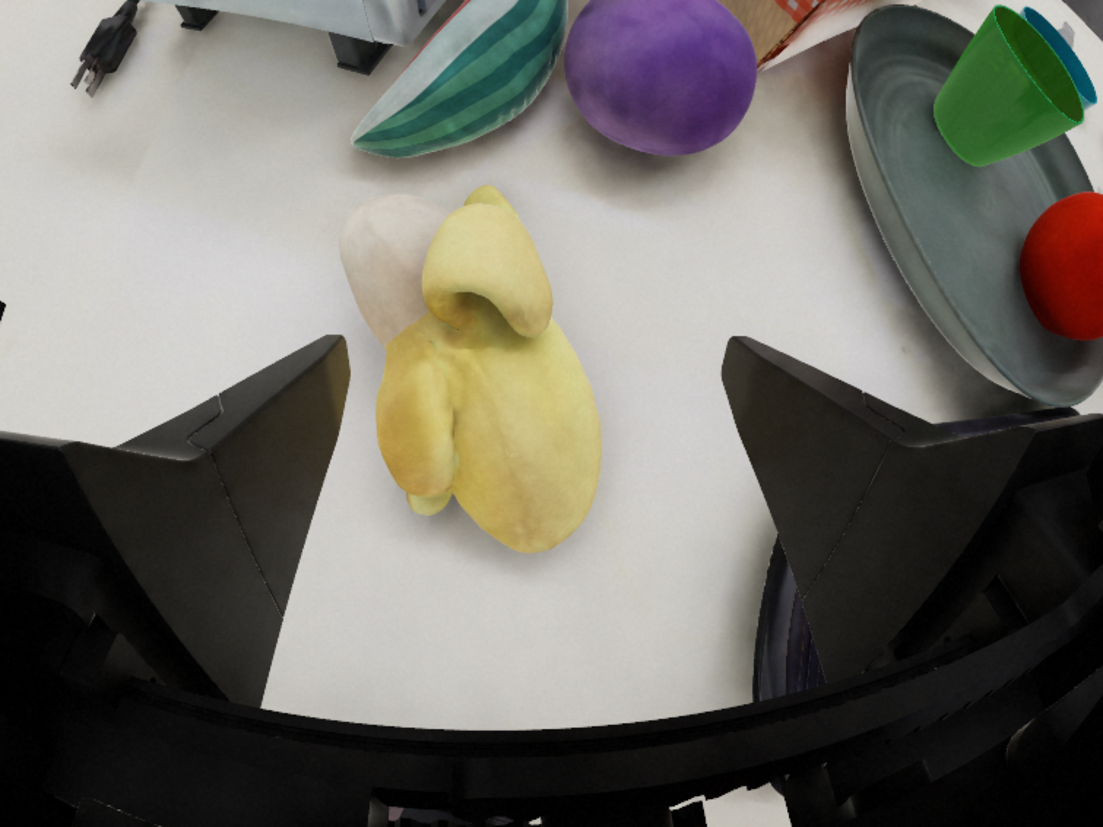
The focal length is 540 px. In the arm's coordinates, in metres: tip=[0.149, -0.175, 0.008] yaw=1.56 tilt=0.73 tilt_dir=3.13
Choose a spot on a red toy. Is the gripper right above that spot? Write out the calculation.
Red toy: at (1071, 240)
Where the gripper would land: (531, 381)
Gap right in the image: about 0.290 m
Gap up in the image: about 0.066 m
Image right, in the arm's axes = (cos(yaw), sin(yaw)) = (cos(1.56), sin(1.56)) = (0.011, 1.000)
Image up, in the arm's axes = (-sin(yaw), cos(yaw)) = (-1.000, 0.011)
Move = gap right * image right + gap up * image up = 0.290 * (0.011, 1.000) + 0.066 * (-1.000, 0.011) = (-0.063, 0.291) m
Goal = tip + move = (0.149, -0.175) + (-0.063, 0.291) = (0.086, 0.116) m
Distance to move = sqrt((-0.063)^2 + 0.291^2) = 0.298 m
Lined up (within 0.02 m)? 0.298 >= 0.02, so no
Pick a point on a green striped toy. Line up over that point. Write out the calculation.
Green striped toy: at (494, 81)
Where the gripper would land: (531, 381)
Gap right in the image: about -0.009 m
Gap up in the image: about 0.117 m
Image right, in the arm's axes = (cos(yaw), sin(yaw)) = (cos(1.56), sin(1.56)) = (0.011, 1.000)
Image up, in the arm's axes = (-sin(yaw), cos(yaw)) = (-1.000, 0.011)
Move = gap right * image right + gap up * image up = -0.009 * (0.011, 1.000) + 0.117 * (-1.000, 0.011) = (-0.117, -0.008) m
Goal = tip + move = (0.149, -0.175) + (-0.117, -0.008) = (0.032, -0.183) m
Distance to move = sqrt((-0.117)^2 + (-0.008)^2) = 0.117 m
Lined up already (within 0.02 m)? 0.117 >= 0.02, so no
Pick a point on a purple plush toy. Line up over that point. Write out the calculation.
Purple plush toy: at (662, 85)
Where the gripper would land: (531, 381)
Gap right in the image: about 0.050 m
Gap up in the image: about 0.106 m
Image right, in the arm's axes = (cos(yaw), sin(yaw)) = (cos(1.56), sin(1.56)) = (0.011, 1.000)
Image up, in the arm's axes = (-sin(yaw), cos(yaw)) = (-1.000, 0.011)
Move = gap right * image right + gap up * image up = 0.050 * (0.011, 1.000) + 0.106 * (-1.000, 0.011) = (-0.105, 0.051) m
Goal = tip + move = (0.149, -0.175) + (-0.105, 0.051) = (0.044, -0.124) m
Distance to move = sqrt((-0.105)^2 + 0.051^2) = 0.117 m
Lined up already (within 0.02 m)? 0.117 >= 0.02, so no
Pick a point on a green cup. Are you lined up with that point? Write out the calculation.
Green cup: at (1027, 78)
Where the gripper would land: (531, 381)
Gap right in the image: about 0.247 m
Gap up in the image: about 0.135 m
Image right, in the arm's axes = (cos(yaw), sin(yaw)) = (cos(1.56), sin(1.56)) = (0.011, 1.000)
Image up, in the arm's axes = (-sin(yaw), cos(yaw)) = (-1.000, 0.011)
Move = gap right * image right + gap up * image up = 0.247 * (0.011, 1.000) + 0.135 * (-1.000, 0.011) = (-0.132, 0.248) m
Goal = tip + move = (0.149, -0.175) + (-0.132, 0.248) = (0.017, 0.073) m
Distance to move = sqrt((-0.132)^2 + 0.248^2) = 0.281 m
Lined up (within 0.02 m)? 0.281 >= 0.02, so no
